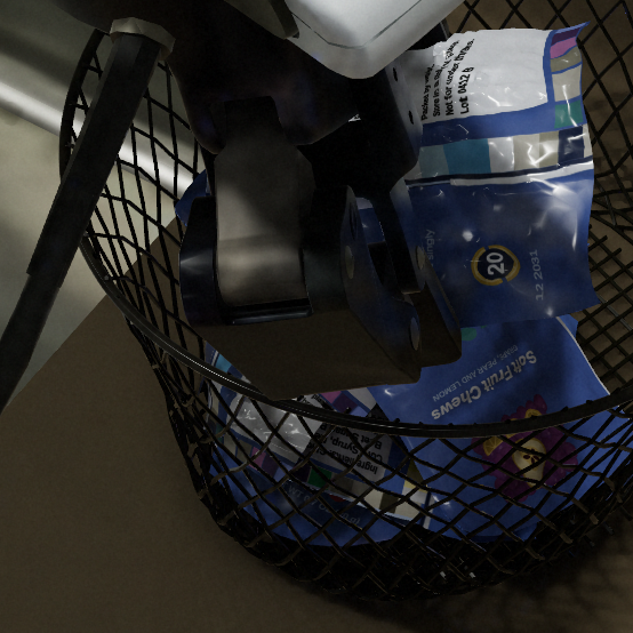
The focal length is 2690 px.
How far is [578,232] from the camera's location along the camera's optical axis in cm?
51.3

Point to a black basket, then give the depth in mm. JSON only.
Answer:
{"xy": [589, 522], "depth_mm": 655}

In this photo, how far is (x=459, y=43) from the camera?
534 mm

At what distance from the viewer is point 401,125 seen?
1.467ft

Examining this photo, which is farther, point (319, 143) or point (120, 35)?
point (319, 143)

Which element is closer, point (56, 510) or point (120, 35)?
point (120, 35)

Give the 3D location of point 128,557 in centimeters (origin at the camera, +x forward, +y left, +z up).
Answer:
(68.0, 4.7, -6.1)

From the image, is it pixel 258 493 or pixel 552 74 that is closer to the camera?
pixel 552 74

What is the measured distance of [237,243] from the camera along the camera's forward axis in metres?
0.414

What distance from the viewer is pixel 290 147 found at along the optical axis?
0.418m

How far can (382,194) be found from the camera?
1.498 ft

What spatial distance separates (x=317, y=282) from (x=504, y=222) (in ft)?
0.364

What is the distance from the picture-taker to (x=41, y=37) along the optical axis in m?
1.039

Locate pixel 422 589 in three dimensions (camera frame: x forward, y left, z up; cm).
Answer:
(65.5, -2.6, -6.6)

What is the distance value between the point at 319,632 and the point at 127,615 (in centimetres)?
4.8

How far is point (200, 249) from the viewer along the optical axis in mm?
416

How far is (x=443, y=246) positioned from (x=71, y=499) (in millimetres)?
207

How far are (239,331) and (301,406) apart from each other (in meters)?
0.147
